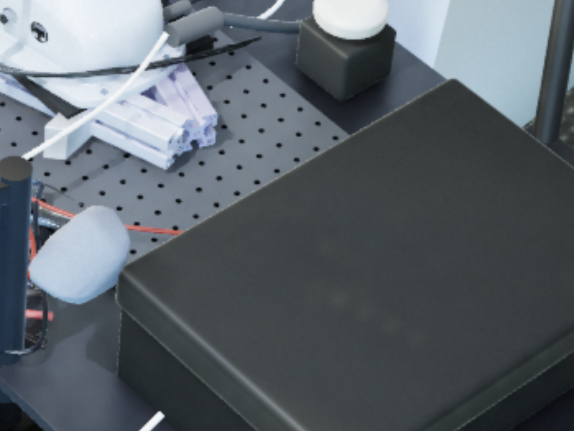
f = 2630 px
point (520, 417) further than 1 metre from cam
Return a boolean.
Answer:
True
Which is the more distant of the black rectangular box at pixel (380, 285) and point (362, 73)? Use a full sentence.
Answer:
Checking the black rectangular box at pixel (380, 285) against point (362, 73), the farther from the camera turns out to be point (362, 73).
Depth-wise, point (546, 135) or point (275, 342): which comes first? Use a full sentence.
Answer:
Of the two, point (546, 135) and point (275, 342), the one nearest the camera is point (275, 342).
